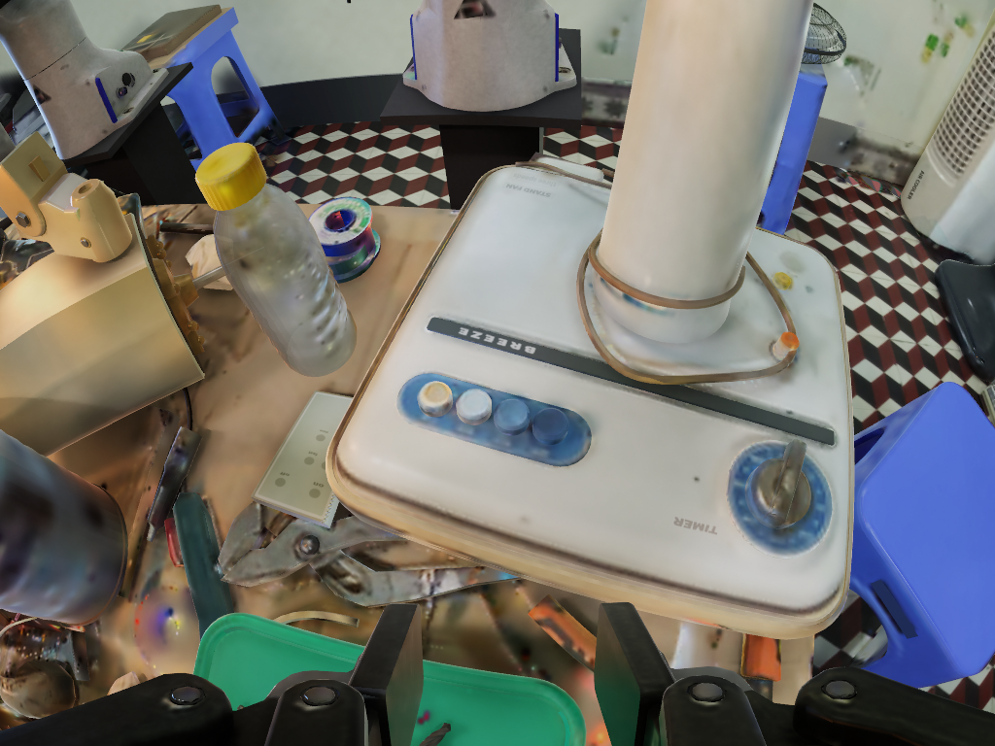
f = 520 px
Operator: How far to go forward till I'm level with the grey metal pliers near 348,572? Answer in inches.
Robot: 6.1 inches.
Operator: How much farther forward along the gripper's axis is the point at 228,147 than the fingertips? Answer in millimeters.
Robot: 95 millimeters.
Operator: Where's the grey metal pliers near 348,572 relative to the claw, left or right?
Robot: Left.
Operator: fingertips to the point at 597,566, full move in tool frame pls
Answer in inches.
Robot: 1.6 inches right, 0.8 inches down, 4.4 inches forward.
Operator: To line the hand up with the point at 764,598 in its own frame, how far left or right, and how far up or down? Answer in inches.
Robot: 4.7 inches right, 1.6 inches down.
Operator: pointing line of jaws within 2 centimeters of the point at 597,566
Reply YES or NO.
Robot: NO.
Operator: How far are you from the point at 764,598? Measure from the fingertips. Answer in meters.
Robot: 0.159 meters.
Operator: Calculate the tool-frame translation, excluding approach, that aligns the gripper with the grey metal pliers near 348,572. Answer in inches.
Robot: 3.2 inches left, 1.6 inches down.
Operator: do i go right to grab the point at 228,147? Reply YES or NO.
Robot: NO.
